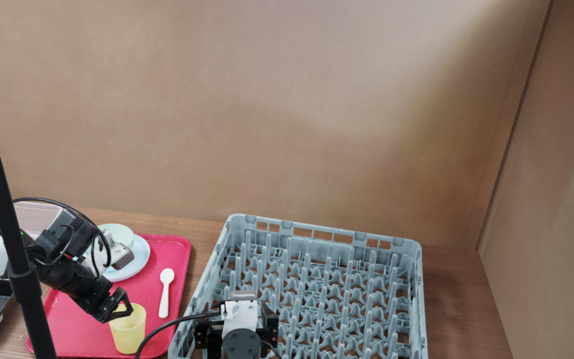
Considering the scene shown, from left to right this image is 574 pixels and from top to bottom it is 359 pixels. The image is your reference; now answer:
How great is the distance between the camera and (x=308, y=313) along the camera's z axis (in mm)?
1248

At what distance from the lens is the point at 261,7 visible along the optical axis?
1.26 meters

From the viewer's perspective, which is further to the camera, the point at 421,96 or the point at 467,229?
the point at 467,229

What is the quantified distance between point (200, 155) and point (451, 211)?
0.69m

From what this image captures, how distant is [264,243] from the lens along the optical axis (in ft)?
4.88

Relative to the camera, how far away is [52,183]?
156.8 cm

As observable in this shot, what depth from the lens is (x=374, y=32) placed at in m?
1.27

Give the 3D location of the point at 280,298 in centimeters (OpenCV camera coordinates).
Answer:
(-1.4, 28.5, 133.7)

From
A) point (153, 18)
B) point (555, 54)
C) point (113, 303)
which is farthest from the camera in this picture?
point (153, 18)

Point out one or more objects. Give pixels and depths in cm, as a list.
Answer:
- white spoon (169,277): 136.0 cm
- grey dishwasher rack (356,256): 145.7 cm

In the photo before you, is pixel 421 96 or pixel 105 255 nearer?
pixel 105 255

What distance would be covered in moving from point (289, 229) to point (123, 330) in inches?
19.53

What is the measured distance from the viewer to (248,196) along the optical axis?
152.9cm

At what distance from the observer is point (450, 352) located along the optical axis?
122.8cm

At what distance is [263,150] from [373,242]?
1.323 feet

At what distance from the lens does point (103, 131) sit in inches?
57.74

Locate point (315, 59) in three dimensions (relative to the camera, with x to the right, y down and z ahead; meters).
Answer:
(0.068, -0.283, 1.311)

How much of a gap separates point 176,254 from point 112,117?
39.0cm
